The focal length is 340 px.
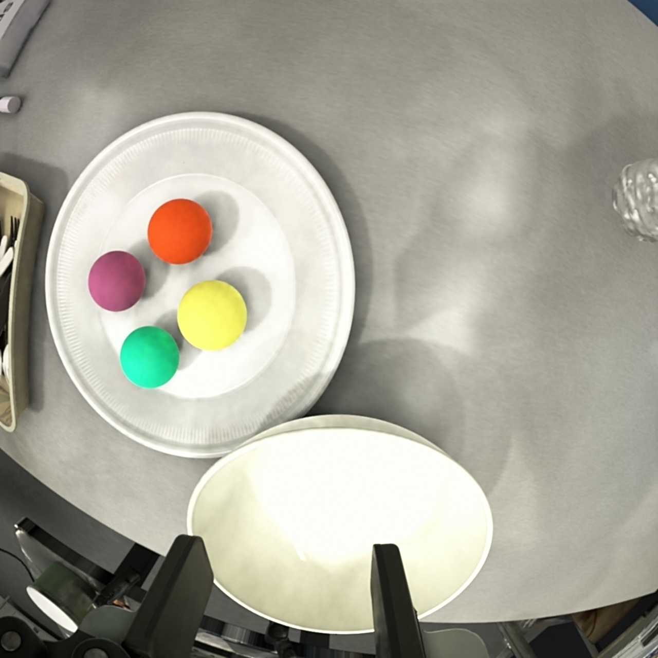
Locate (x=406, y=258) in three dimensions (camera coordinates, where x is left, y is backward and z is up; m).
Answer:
(-0.047, -0.199, 0.043)

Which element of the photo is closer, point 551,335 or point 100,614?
point 100,614

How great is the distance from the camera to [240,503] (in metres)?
0.204

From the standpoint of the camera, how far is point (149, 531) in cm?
25.0

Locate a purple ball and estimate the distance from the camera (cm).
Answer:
[119,277], 17.0 cm

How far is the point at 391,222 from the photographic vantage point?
19.6cm

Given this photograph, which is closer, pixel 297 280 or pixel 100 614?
pixel 100 614

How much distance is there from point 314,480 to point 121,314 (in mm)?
182

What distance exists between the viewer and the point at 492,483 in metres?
0.226

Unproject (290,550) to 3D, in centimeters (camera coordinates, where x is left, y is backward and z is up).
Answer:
(2.9, -21.7, -16.9)

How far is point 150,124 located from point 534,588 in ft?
1.840

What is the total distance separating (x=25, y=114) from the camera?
0.599ft

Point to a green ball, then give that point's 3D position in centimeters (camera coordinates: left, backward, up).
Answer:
(139, 356), at (11.0, -17.3, -1.6)

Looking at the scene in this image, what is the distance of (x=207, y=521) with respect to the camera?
0.569 ft

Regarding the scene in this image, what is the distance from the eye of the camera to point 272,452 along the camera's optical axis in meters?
0.203

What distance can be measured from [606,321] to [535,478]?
0.141m

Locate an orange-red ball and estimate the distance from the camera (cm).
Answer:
[186,234], 16.4 cm

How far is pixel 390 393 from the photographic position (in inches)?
8.45

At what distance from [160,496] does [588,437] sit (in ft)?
1.222

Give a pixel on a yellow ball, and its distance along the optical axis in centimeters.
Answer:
(212, 327), 16.9 centimeters

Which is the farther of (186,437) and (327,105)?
(186,437)
